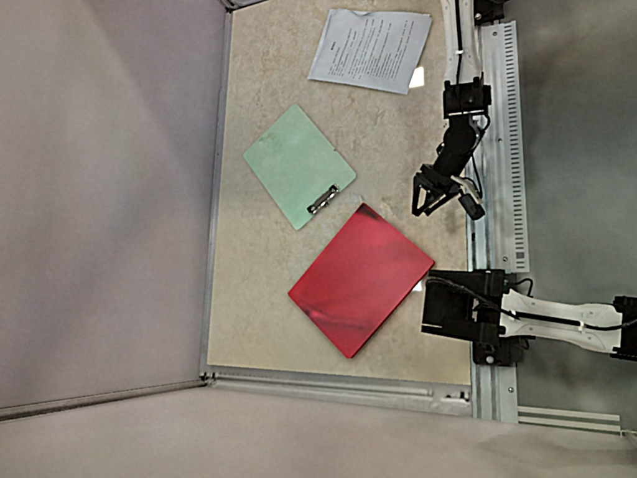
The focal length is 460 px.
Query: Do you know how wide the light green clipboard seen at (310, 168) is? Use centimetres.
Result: 21.9
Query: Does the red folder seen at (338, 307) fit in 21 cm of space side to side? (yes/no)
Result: No.
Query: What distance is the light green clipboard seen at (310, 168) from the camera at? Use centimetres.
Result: 124.6
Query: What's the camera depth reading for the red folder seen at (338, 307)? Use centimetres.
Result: 112.2
